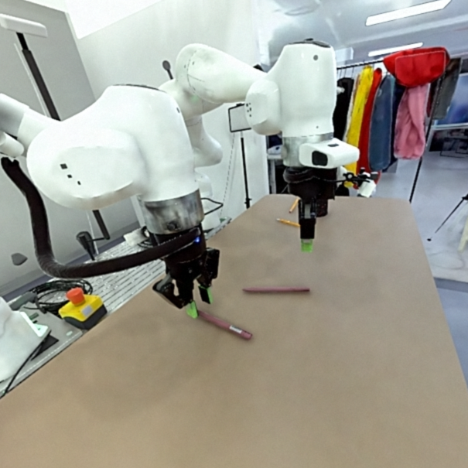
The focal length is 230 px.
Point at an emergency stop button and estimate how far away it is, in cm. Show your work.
Location: (87, 315)
Endpoints: (68, 303), (101, 318)
Size in the image = √((101 - 68)² + (318 - 303)²) = 36 px
Physical size ≈ 9.8 cm
Depth = focal length × physical size / size in the image = 230 × 9.8 / 36 = 62.6 cm
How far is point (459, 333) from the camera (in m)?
1.335
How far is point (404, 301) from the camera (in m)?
0.430
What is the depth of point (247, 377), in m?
0.333
